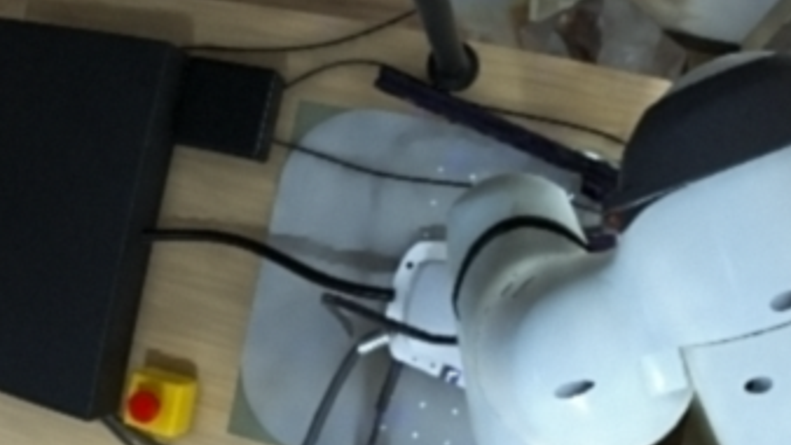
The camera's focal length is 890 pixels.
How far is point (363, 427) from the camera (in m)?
1.063
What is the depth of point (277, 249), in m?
1.098
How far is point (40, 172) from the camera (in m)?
1.078
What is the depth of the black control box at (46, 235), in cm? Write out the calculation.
Physical span ≈ 47.5 cm
Edges: (13, 395), (89, 30)
Apparent span = √((89 − 13)² + (395 − 30)²) = 373 px
Distance from the camera = focal length × physical span ÷ apparent span = 890 × 47.5 ÷ 373 = 113.3 cm
